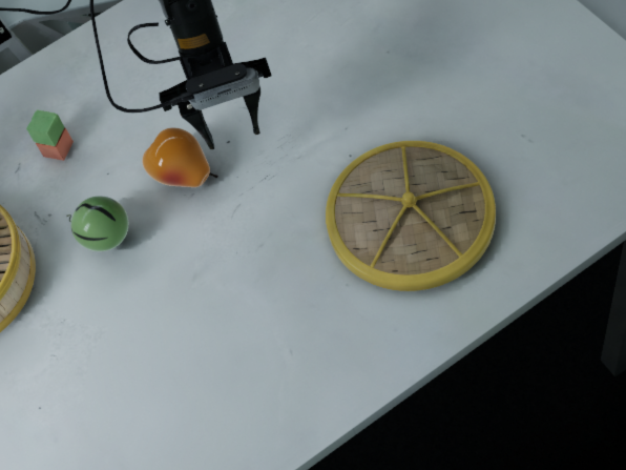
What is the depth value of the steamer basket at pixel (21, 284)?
1.46 meters or so.
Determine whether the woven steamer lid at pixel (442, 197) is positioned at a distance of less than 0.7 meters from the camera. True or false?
False.
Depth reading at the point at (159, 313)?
Its depth is about 1.44 meters.
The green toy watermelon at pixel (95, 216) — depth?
I'd estimate 1.44 meters.
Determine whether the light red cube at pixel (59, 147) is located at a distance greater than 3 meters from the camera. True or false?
False.
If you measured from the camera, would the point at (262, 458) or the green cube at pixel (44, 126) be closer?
The point at (262, 458) sits closer.
